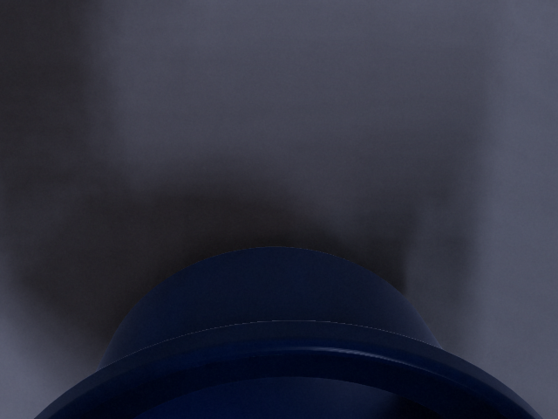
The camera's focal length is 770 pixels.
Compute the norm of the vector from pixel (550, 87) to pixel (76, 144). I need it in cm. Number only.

8.7

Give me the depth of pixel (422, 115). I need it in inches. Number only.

5.6

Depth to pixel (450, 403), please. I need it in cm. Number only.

9.1

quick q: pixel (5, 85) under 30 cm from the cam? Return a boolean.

true

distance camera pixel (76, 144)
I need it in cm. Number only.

14.2

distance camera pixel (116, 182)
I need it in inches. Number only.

5.7

